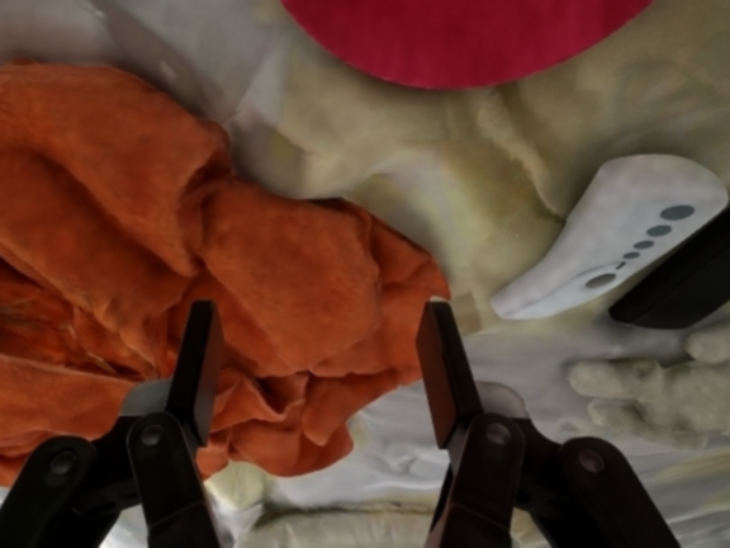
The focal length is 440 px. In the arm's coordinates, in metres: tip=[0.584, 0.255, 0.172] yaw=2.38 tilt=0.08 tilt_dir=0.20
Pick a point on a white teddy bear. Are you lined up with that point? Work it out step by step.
White teddy bear: at (688, 400)
Spot straight below the gripper: (325, 164)
Offset right in the picture ≈ 0.296 m
Offset up in the picture ≈ -0.214 m
Picture right, in the arm's axes = (cos(yaw), sin(yaw)) = (cos(2.38), sin(2.38)) = (-0.724, 0.690)
Picture up, in the arm's axes = (-sin(yaw), cos(yaw)) = (-0.690, -0.724)
Move = offset right × picture right + offset up × picture up = 0.296 × (-0.724, 0.690) + (-0.214) × (-0.690, -0.724) = (-0.067, 0.359) m
Target = tip + move = (0.584, 0.255) + (-0.067, 0.359) = (0.517, 0.614) m
Length of the move = √((-0.067)² + 0.359²) = 0.365 m
Lined up (within 0.02 m)? 0.365 ≥ 0.02, so no
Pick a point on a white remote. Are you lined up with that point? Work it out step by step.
White remote: at (576, 268)
Spot straight below the gripper: (325, 164)
Offset right in the picture ≈ 0.134 m
Offset up in the picture ≈ -0.057 m
Picture right, in the arm's axes = (cos(yaw), sin(yaw)) = (cos(2.38), sin(2.38)) = (-0.724, 0.690)
Picture up, in the arm's axes = (-sin(yaw), cos(yaw)) = (-0.690, -0.724)
Move = offset right × picture right + offset up × picture up = 0.134 × (-0.724, 0.690) + (-0.057) × (-0.690, -0.724) = (-0.058, 0.134) m
Target = tip + move = (0.584, 0.255) + (-0.058, 0.134) = (0.526, 0.389) m
Length of the move = √((-0.058)² + 0.134²) = 0.146 m
Lined up (within 0.02 m)? 0.146 ≥ 0.02, so no
